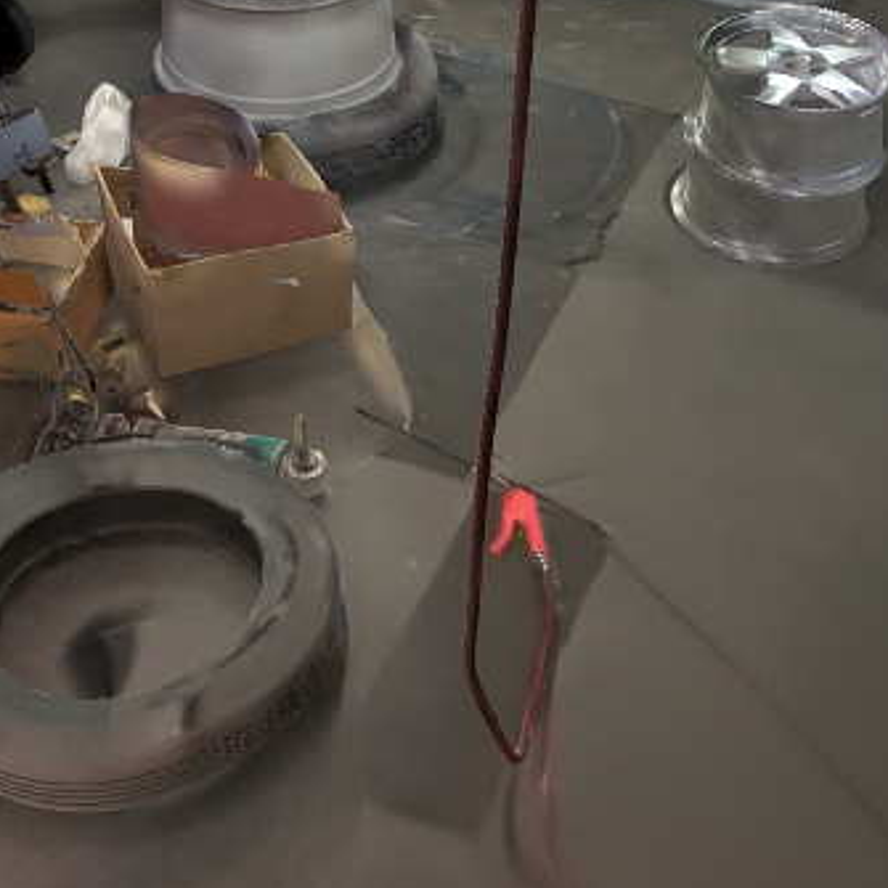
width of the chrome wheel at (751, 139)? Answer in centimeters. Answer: I'd estimate 32 cm.
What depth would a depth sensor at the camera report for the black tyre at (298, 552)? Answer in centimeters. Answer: Around 212 cm.
